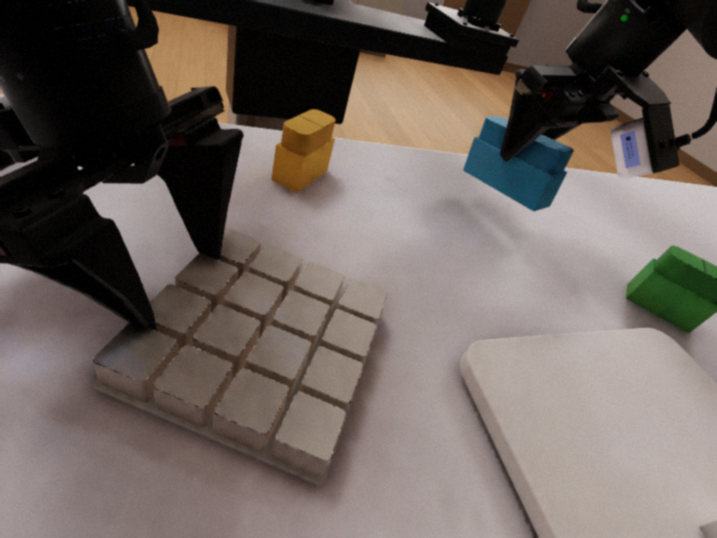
> What depth would a depth sensor at the camera report for the yellow block at <291, 161>? I need it in cm. A rough figure will do. Leave out the unit.
36
> What depth would a depth sensor at the camera report for the surface at <611, 11>? I need it in cm. A rough figure will do. Leave out the unit.
29
> What depth would a depth sensor at the camera report for the green block at <684, 290>? I need it in cm. A rough figure will do. Leave out the unit.
37
> What depth would a depth sensor at the camera report for the blue block at <528, 183>? I need it in cm. A rough figure will do. Leave out the unit.
38
> What depth would a depth sensor at the camera report for the surface at <577, 229>? I need it in cm. A rough figure will do. Leave out the unit.
48
